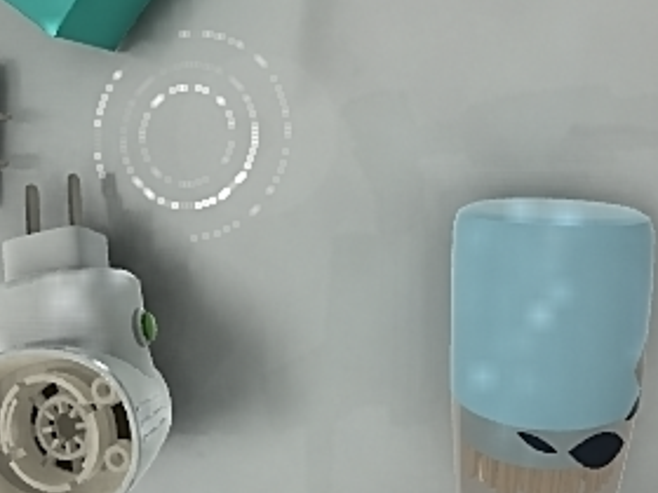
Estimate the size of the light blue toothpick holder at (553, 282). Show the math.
True span ≈ 4.8 cm
Opposite edges: (552, 200), (552, 429)
Apparent span = 429 - 200 = 229 px
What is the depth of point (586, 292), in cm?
10.5
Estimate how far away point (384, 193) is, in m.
0.142
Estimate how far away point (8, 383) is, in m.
0.112
